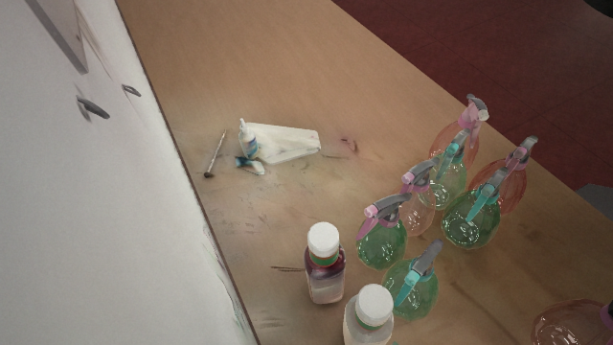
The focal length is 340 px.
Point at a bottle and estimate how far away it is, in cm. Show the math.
Position in the image: (326, 291)
Edges: (306, 274), (344, 273)
Apparent span = sqrt((344 - 306)^2 + (274 - 273)^2) = 38 px
Real span ≈ 5.3 cm
Depth = focal length * real span / apparent span = 340 * 5.3 / 38 = 47.4 cm
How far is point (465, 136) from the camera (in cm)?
53.2
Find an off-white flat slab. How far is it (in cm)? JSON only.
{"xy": [275, 149], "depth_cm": 76.2}
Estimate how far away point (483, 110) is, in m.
0.540
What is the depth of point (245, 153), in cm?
74.8
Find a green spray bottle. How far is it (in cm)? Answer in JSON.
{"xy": [473, 219], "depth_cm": 54.3}
